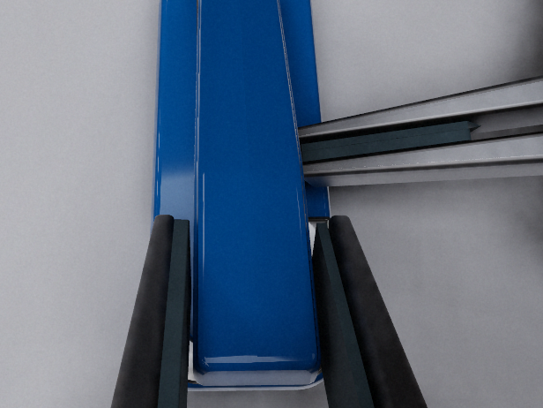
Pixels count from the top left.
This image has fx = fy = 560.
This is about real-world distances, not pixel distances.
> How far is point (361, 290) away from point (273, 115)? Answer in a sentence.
They're about 4.4 centimetres apart.
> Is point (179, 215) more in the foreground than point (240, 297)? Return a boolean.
false
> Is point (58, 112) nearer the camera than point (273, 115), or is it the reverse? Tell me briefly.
Point (273, 115), I think.
